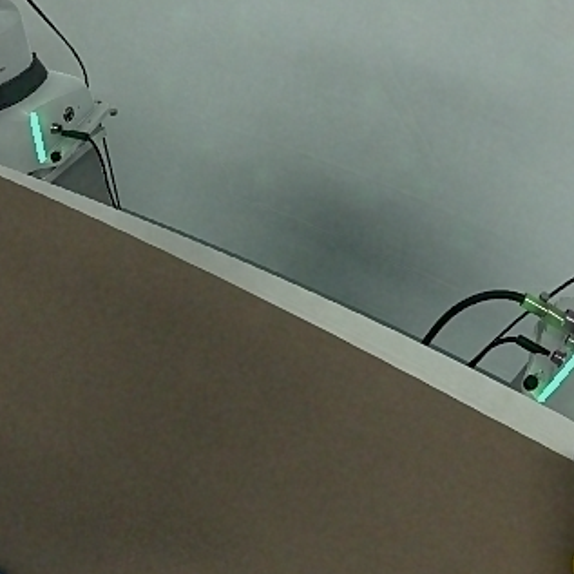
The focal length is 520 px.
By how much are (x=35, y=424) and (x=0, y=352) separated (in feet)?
0.241

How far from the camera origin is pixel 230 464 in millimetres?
311

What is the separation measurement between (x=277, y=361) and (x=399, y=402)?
0.293 ft

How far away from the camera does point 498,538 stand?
0.286 meters

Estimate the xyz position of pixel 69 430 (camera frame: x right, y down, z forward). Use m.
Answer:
(-0.146, 0.093, 0.317)

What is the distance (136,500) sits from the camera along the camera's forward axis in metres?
0.291

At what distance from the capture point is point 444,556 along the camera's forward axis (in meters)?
0.278

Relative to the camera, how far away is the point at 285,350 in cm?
36.5

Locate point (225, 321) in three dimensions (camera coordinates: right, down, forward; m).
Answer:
(-0.045, 0.025, 0.378)

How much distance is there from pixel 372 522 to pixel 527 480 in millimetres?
116

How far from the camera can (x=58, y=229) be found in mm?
433

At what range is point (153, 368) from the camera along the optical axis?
35.1 cm

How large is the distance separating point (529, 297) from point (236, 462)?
1.154 feet

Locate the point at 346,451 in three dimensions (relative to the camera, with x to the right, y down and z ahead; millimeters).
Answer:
(39, 105, 320)

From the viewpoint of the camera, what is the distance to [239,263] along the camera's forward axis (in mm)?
415

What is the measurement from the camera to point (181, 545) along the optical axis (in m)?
0.275
